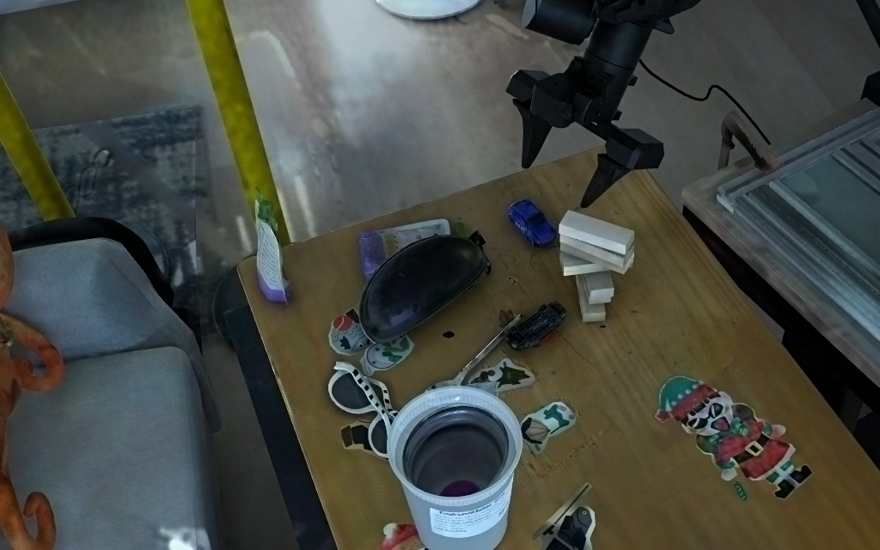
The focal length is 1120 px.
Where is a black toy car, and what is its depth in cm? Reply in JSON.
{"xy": [516, 336], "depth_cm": 119.2}
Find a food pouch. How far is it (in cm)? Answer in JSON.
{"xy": [270, 265], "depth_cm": 122.2}
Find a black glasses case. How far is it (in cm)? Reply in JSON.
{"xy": [430, 278], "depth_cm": 120.5}
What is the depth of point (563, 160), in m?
1.39
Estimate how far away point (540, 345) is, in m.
1.20
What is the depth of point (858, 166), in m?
1.66
